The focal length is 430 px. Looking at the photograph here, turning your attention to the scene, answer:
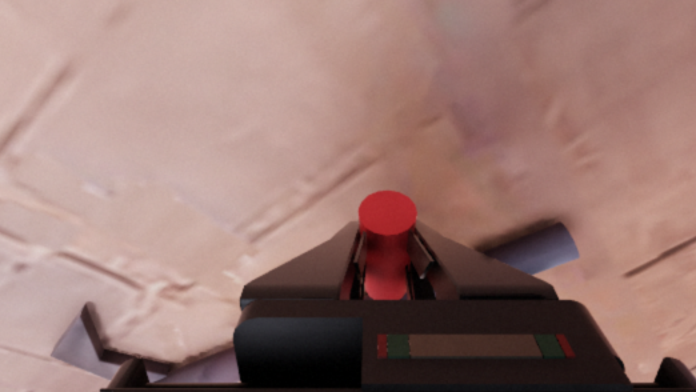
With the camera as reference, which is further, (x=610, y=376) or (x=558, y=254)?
(x=558, y=254)

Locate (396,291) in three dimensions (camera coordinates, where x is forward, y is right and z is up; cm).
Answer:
(16.5, 1.9, -3.7)

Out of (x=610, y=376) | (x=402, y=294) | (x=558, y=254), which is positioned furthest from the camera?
(x=558, y=254)

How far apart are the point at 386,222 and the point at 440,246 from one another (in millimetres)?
26

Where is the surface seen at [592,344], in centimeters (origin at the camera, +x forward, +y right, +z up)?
(7.3, 4.3, -2.6)

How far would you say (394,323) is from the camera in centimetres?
7.9

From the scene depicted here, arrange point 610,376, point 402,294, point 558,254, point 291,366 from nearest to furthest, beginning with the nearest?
point 610,376, point 291,366, point 402,294, point 558,254

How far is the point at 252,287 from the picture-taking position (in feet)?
0.298

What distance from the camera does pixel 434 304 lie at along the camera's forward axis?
8.3cm

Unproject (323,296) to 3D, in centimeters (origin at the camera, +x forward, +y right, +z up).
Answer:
(8.8, -0.5, -2.1)

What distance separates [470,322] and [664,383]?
0.034m

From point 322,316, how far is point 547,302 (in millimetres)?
44

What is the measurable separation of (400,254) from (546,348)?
7.6cm

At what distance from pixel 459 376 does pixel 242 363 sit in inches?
1.72

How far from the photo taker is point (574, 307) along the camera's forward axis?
8.1 centimetres

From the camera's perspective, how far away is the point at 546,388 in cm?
6.7

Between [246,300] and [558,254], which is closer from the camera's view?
[246,300]

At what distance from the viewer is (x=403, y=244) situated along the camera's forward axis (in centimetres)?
14.3

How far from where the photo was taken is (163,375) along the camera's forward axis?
266mm

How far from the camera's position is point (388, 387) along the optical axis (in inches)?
2.69

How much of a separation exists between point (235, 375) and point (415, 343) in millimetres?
204

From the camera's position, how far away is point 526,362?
0.070m

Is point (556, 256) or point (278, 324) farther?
point (556, 256)
